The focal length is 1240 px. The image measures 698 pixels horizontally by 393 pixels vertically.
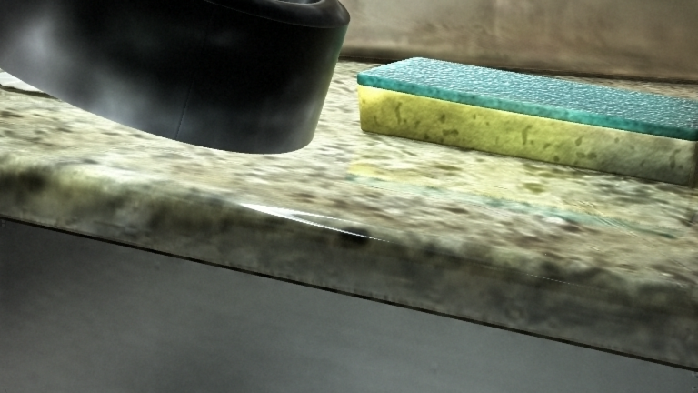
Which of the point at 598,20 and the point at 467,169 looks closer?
the point at 467,169

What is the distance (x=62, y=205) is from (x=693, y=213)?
181 mm

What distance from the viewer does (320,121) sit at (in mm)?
447

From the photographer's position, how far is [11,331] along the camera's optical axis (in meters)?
0.35

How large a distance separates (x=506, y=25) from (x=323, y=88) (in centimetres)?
43.1

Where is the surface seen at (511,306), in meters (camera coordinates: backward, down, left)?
(-0.293, 0.026, -0.038)

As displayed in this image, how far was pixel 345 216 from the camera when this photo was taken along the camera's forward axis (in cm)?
31.1

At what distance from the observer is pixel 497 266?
0.29 m

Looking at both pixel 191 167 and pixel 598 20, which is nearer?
pixel 191 167

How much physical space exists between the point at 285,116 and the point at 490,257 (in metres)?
0.07

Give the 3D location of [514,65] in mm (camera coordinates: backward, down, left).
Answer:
(-677, -71, -91)

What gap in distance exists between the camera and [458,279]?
0.972ft

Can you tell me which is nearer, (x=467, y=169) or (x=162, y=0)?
(x=162, y=0)

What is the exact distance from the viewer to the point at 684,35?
2.365 ft

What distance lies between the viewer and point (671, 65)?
28.26 inches

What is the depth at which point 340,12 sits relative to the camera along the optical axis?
0.864 feet
